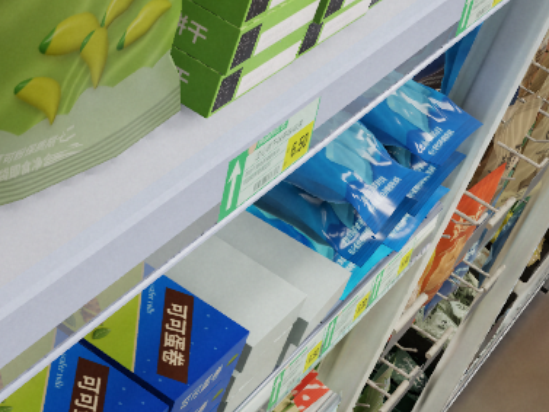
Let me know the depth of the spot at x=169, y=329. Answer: Close to 0.773 m.
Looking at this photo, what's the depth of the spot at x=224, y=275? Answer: Somewhere near 0.862 m.
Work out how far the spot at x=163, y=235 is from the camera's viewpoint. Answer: I'd estimate 0.549 m.
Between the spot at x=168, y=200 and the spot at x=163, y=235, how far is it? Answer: Around 0.022 m.
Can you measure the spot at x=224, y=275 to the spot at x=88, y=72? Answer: Best guess: 0.382 m.
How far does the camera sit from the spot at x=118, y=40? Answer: Approximately 0.496 m.
